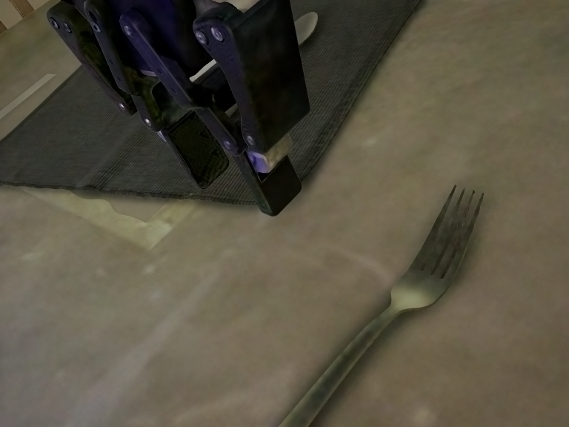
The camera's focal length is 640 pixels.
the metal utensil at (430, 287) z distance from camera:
32 centimetres
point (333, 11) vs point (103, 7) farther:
point (333, 11)
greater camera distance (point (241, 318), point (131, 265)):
point (131, 265)
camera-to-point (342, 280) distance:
35 centimetres
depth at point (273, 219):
41 centimetres
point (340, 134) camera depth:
45 centimetres
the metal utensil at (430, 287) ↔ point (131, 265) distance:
21 centimetres
